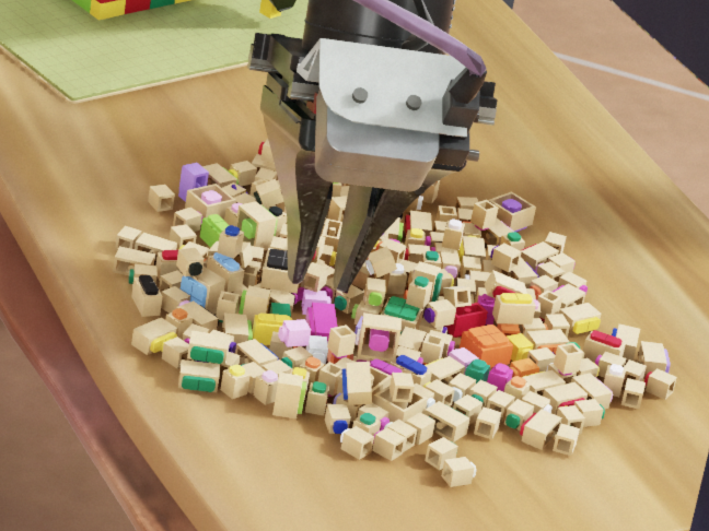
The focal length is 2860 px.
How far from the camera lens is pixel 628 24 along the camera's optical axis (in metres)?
2.656

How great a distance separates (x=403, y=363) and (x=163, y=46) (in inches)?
11.78

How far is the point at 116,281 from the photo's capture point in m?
1.219

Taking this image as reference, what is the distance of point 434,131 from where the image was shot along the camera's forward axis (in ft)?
3.393

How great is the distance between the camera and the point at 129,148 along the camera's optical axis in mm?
1322

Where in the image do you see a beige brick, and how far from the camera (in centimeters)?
(502,257), 125.7 centimeters

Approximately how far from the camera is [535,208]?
1.308 metres

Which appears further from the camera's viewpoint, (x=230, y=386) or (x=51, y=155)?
(x=51, y=155)

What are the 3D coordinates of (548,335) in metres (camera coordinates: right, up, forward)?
(0.083, -0.030, 1.218)

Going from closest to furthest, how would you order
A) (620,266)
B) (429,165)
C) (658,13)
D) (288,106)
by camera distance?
(658,13)
(429,165)
(288,106)
(620,266)

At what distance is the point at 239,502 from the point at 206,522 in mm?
15

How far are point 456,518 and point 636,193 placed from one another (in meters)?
0.300

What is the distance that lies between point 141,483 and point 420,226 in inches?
8.71

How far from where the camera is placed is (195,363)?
1158 mm

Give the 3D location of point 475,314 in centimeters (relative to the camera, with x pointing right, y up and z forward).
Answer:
(5.2, -2.1, 121.7)

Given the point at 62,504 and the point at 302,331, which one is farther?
the point at 62,504

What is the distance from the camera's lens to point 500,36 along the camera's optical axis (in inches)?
58.46

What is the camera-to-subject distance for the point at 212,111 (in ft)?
4.478
